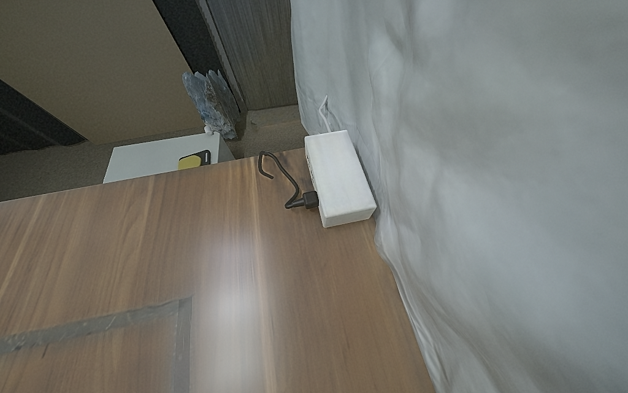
At what distance from the camera does the crumpled plastic bag at x=205, y=92 appear? Tell me briefly.
About 1165 mm from the camera.
Depth reading at the white power strip box at x=332, y=158? Tell me briefly.
Maybe 301 mm.
What distance is point x=111, y=245 from the camera at? Tell me briefly.
Depth: 300 mm.
Checking: how far is point x=66, y=363 from my camera right now? Tell me briefly.
It's roughly 238 mm from the lens.
What is the distance between the camera and point x=626, y=223? Tell me briefly.
Close to 69 mm.
At what distance from the camera does point x=214, y=100 appear? Tell me briefly.
That's 1182 mm.
Between point x=476, y=32 and point x=436, y=283, which is further from where the shot was taken? Tell me briefly.
Point x=436, y=283 is more distant.
